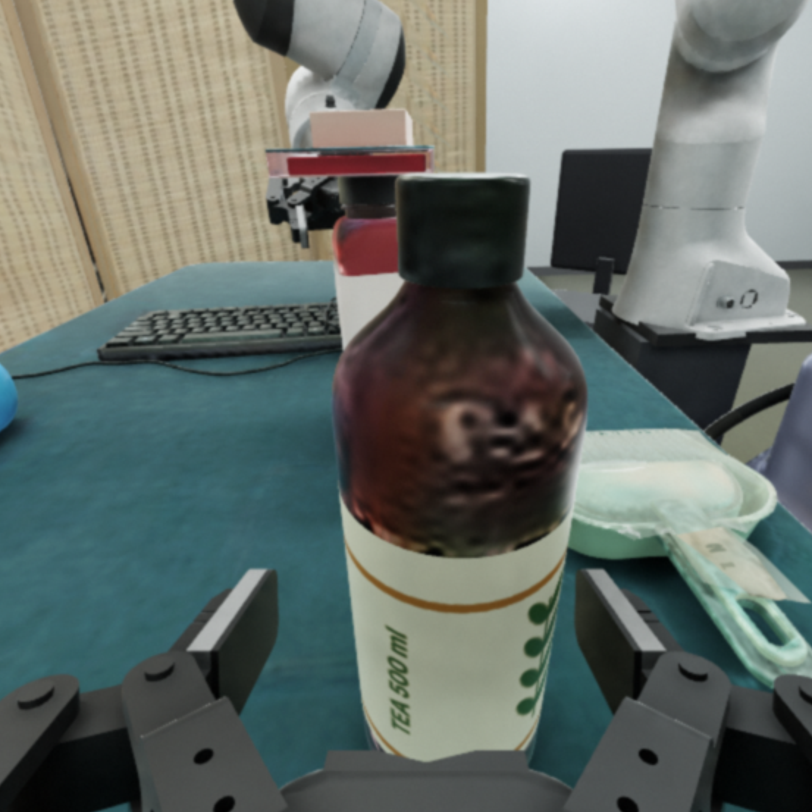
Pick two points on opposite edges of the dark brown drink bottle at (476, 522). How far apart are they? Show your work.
Real span ≈ 5.6 cm
Endpoints: (342, 521), (571, 524)
Span in the image = sqrt((571 - 342)^2 + (524 - 521)^2) = 229 px
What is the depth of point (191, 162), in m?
1.01
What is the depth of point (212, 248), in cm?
109.4
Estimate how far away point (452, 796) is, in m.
0.07
